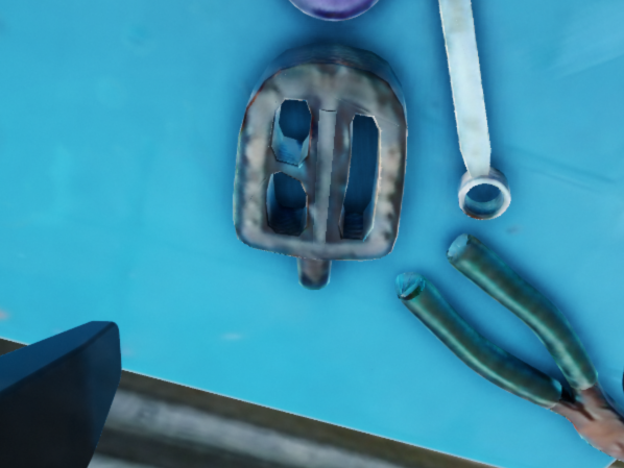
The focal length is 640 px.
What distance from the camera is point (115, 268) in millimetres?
300

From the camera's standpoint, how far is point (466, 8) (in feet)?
0.681

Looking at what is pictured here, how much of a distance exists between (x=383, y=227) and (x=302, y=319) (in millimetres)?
82

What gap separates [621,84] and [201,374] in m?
0.241

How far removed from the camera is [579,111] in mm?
233

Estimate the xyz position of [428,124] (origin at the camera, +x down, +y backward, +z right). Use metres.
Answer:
(-0.042, -0.242, 0.045)

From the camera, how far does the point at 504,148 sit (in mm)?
245

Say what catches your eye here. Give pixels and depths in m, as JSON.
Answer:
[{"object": "bicycle pedal", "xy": [308, 238], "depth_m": 0.254}, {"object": "combination wrench", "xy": [458, 17], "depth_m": 0.210}, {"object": "green handled pliers", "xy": [580, 405], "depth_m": 0.314}]

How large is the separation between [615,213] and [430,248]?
0.077 meters

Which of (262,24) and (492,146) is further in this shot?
(492,146)

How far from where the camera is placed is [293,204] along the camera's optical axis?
27.0cm

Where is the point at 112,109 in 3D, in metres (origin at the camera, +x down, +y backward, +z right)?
(-0.048, -0.251, -0.078)

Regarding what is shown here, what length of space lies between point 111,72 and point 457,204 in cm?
14.6

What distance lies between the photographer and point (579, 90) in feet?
0.750

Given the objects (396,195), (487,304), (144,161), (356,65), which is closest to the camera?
(356,65)

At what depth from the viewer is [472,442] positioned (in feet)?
1.161

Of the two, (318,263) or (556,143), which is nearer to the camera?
(556,143)

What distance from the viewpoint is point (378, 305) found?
0.300m
